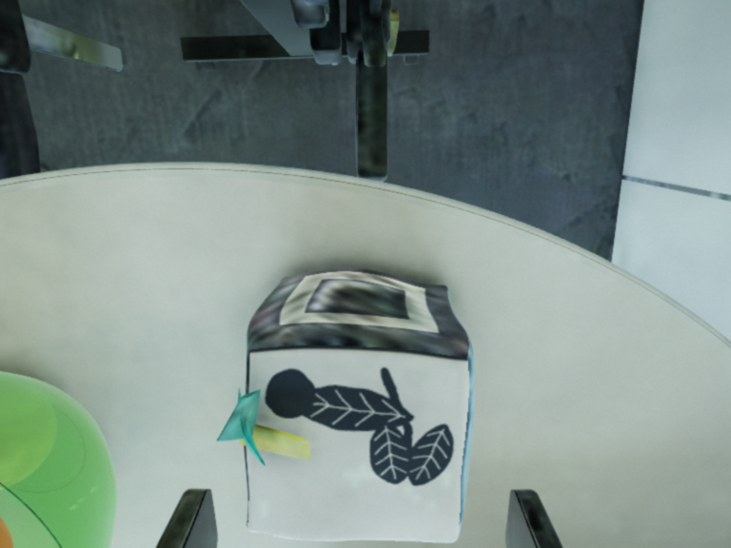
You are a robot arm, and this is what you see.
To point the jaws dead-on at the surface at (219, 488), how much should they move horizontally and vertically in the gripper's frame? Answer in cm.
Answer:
left: 8.2 / down: 8.8
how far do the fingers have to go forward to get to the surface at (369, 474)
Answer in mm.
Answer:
13
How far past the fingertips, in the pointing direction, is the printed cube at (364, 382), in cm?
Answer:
1.4
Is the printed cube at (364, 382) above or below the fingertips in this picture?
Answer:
above
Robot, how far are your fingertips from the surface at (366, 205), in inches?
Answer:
4.7
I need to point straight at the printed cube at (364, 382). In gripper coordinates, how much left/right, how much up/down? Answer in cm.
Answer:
right: 0.1 / up: 2.8
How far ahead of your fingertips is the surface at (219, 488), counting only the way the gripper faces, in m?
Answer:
0.095
